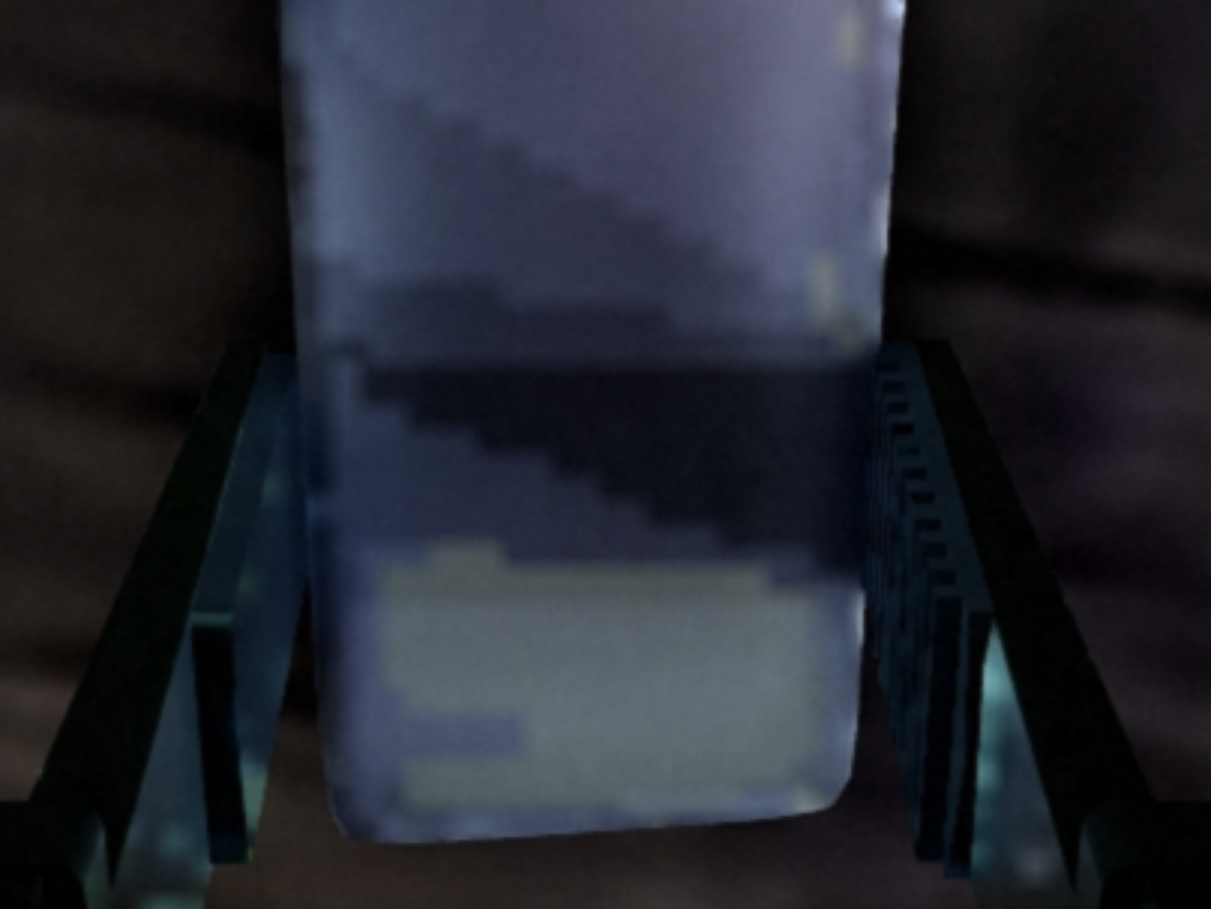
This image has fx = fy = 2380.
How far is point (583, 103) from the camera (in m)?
0.197
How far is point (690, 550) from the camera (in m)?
0.219
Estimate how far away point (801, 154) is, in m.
0.202
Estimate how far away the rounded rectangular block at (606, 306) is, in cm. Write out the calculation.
Actual size ≈ 5.1 cm
Endpoints: (294, 315), (880, 300)
Apparent size = √((880 − 294)² + (315 − 300)²) = 586 px
Depth = focal length × actual size ÷ apparent size = 2380 × 5.1 ÷ 586 = 20.7 cm
